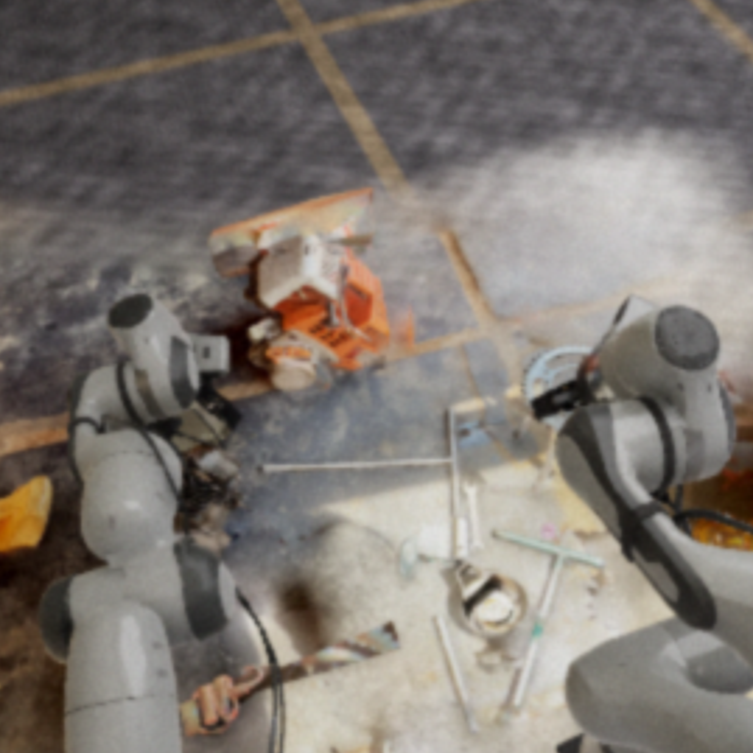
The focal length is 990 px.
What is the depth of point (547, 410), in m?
1.182
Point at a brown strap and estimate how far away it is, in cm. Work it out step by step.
Position in the image: (228, 701)
Opposite edges: (186, 733), (257, 666)
Size in the image = sqrt((257 - 186)^2 + (733 - 666)^2) = 98 px
Real size: about 13.2 cm
Distance = focal length * real size / size in the image = 990 * 13.2 / 98 = 133.3 cm
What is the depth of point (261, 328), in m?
1.680
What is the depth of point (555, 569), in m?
1.560
